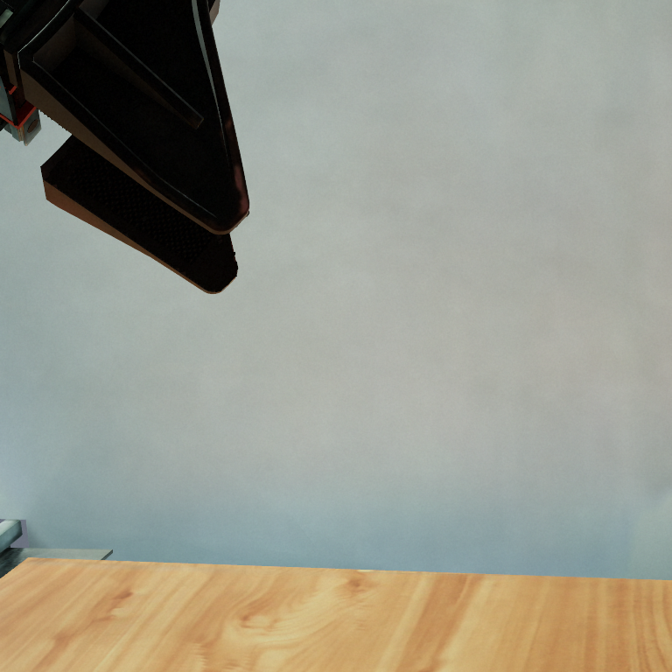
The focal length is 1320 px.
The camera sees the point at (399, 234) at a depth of 28.1 inches.
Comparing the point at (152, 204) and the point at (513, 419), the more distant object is the point at (513, 419).
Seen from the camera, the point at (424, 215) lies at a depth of 27.9 inches.
